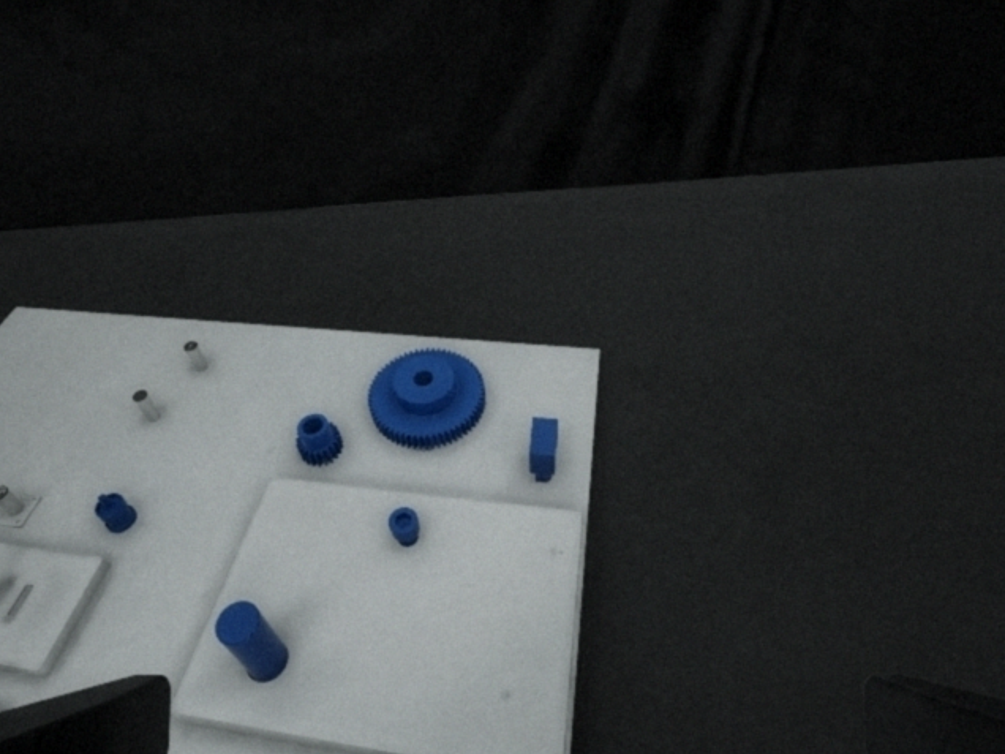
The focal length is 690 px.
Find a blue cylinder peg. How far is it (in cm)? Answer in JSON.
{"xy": [259, 647], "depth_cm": 25.4}
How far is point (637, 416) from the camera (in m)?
0.369
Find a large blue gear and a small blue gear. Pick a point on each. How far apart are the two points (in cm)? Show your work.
Large blue gear: at (402, 407), depth: about 36.2 cm
Small blue gear: at (312, 443), depth: about 34.5 cm
Gap across the image: about 4.6 cm
Depth gap = 36.2 - 34.5 = 1.7 cm
Distance = sqrt(gap across the image^2 + depth gap^2) = sqrt(4.6^2 + 1.7^2) = 4.9 cm
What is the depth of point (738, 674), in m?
0.278
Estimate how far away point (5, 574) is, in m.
0.316
